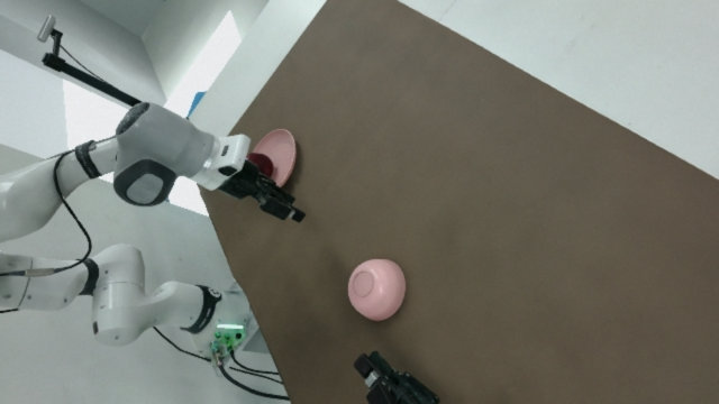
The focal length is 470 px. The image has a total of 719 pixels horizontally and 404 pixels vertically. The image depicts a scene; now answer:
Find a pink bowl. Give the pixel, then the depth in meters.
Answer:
(380, 290), 0.853 meters

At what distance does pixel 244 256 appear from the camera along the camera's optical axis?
1230 mm

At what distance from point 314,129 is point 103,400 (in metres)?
1.021

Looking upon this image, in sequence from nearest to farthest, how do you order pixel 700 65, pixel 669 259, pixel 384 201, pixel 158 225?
1. pixel 669 259
2. pixel 700 65
3. pixel 384 201
4. pixel 158 225

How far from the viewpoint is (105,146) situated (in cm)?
85.9

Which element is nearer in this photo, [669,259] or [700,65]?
[669,259]

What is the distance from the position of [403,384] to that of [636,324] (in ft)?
1.052

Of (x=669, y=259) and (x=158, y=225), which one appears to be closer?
(x=669, y=259)

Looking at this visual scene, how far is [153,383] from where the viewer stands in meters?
1.559

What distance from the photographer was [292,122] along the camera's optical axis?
1294 mm

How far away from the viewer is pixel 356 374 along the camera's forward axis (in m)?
0.884

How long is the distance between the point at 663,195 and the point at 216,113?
135.9 cm

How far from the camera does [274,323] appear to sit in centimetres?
107.2

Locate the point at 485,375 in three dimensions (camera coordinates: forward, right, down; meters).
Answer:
(0.731, 0.196, 0.270)

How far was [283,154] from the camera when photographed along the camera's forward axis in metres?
1.262

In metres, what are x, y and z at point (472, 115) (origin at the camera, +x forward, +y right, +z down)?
(0.910, 0.219, -0.169)

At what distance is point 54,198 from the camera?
2.717 feet

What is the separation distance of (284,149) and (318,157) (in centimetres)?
14.2
